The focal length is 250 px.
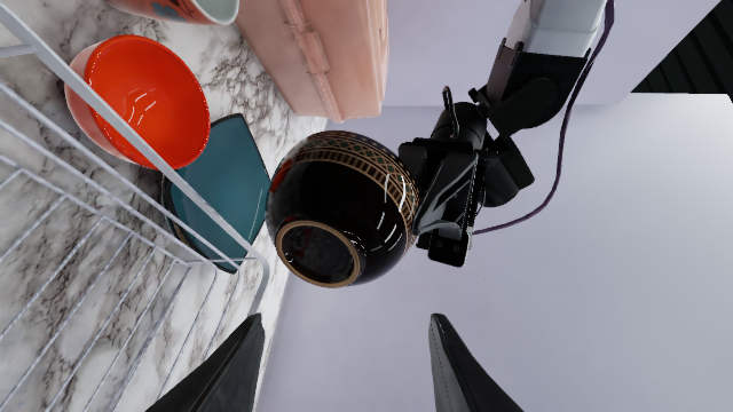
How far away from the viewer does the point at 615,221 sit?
659mm

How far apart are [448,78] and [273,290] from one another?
2.556 feet

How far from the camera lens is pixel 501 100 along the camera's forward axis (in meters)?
0.240

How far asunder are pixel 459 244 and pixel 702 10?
0.858 meters

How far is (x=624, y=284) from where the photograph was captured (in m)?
0.597

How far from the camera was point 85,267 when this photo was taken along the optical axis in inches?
9.11

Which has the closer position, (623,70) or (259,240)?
(259,240)

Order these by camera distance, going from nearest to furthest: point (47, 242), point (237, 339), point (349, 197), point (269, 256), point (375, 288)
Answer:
point (237, 339)
point (349, 197)
point (47, 242)
point (269, 256)
point (375, 288)

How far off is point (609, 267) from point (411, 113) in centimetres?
69.1

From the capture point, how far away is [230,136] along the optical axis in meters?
0.363

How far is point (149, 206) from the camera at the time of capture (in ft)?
0.936

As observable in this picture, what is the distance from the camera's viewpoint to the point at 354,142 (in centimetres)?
15.1

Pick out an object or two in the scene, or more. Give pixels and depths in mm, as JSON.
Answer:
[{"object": "black bowl", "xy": [349, 237], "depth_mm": 135}, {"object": "white wire dish rack", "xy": [12, 21], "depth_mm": 107}]

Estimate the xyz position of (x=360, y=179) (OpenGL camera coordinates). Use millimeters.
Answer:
(-3, 15, -138)

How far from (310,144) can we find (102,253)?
252 millimetres

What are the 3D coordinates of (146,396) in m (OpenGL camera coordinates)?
(-0.260, -0.225, -0.298)

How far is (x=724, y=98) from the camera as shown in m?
0.781

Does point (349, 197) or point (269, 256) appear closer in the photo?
point (349, 197)
